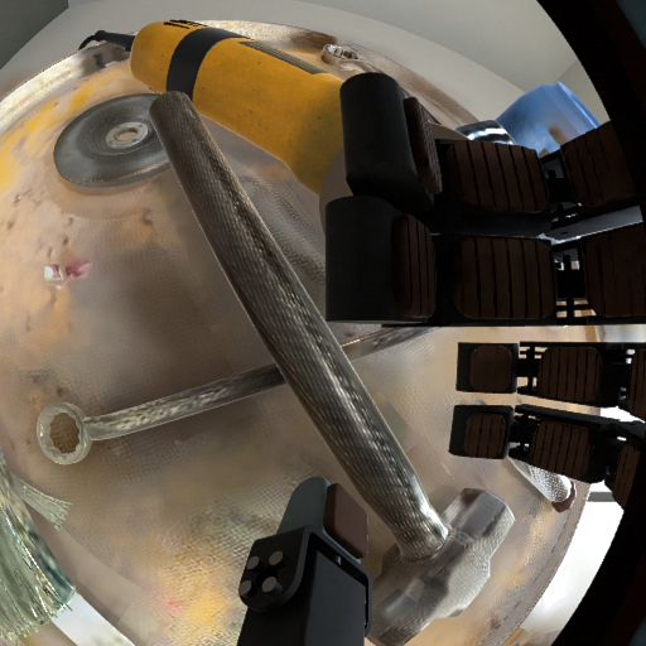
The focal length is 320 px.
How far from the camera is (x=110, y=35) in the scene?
0.508 ft

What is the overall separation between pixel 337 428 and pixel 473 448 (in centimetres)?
5.4

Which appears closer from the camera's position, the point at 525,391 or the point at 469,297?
the point at 469,297

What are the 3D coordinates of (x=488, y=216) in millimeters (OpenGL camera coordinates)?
(37, 24, -62)

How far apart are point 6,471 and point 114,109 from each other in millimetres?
237

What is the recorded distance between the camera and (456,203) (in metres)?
0.06

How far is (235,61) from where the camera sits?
13.4cm

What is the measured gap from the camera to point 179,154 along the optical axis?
131mm

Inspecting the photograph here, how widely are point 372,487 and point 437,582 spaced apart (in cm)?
5.9

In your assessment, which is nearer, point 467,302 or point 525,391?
point 467,302

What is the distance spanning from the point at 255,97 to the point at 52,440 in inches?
8.14

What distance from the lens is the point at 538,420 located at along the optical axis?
0.10 metres

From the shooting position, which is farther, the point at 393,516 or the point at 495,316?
the point at 393,516

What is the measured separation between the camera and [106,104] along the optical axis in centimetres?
15.8

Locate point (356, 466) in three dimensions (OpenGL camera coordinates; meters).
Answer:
(0.013, -0.058, -0.118)

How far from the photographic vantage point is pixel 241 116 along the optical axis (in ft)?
0.51

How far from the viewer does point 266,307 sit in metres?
0.12
